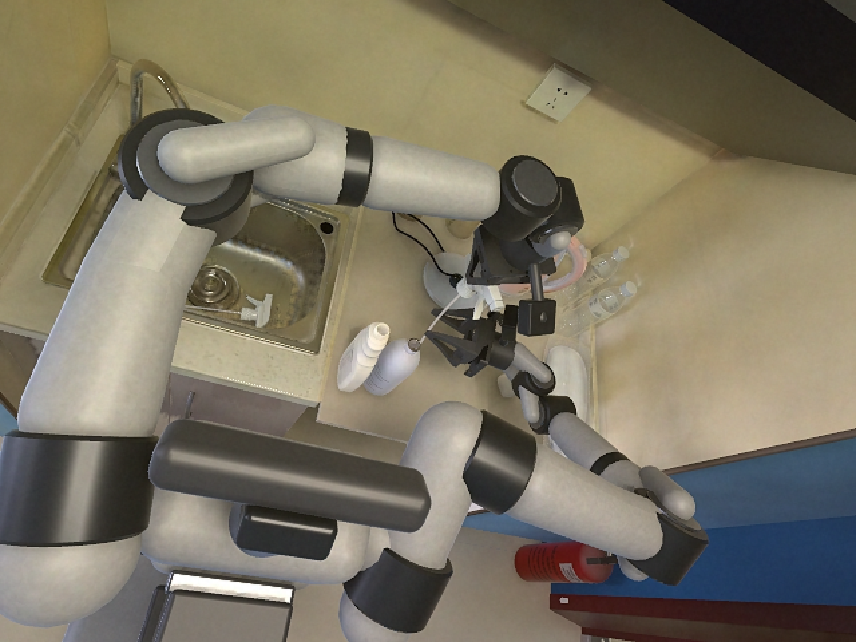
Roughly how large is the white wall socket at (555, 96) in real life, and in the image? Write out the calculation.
Real span ≈ 9.3 cm
Edges: (543, 113), (574, 73)
Apparent span = √((574 - 543)² + (113 - 73)²) = 51 px
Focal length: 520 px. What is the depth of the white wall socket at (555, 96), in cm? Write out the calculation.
Distance from the camera = focal length × real span / apparent span = 520 × 9.3 / 51 = 94.8 cm
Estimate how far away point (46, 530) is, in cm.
29.4
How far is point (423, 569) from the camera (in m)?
0.484
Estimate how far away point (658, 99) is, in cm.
88.5
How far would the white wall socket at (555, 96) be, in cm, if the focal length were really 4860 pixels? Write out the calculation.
Distance from the camera = focal length × real span / apparent span = 4860 × 9.3 / 51 = 886.2 cm
